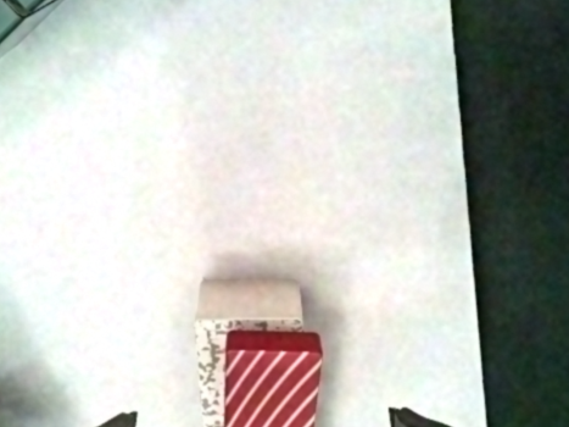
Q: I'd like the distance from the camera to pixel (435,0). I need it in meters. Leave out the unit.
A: 0.145
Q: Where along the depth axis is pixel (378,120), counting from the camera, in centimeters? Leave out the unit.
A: 15.8
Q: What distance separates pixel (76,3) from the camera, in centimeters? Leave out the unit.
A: 14.1
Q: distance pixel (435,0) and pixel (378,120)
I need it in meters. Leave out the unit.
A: 0.031
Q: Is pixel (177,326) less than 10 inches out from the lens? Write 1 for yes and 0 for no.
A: 1
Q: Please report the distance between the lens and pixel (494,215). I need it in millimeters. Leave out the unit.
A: 180
